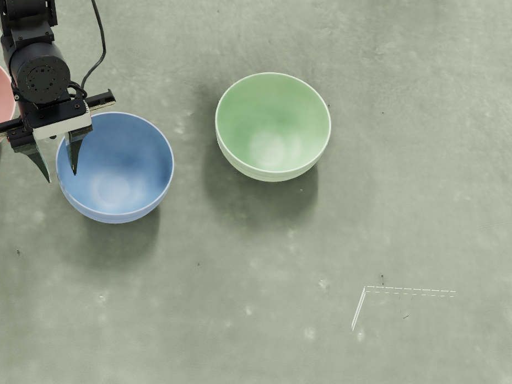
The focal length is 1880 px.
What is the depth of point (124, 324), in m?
2.295
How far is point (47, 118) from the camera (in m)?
2.162
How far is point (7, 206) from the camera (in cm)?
235.9
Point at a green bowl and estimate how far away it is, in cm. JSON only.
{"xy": [274, 124], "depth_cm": 243.9}
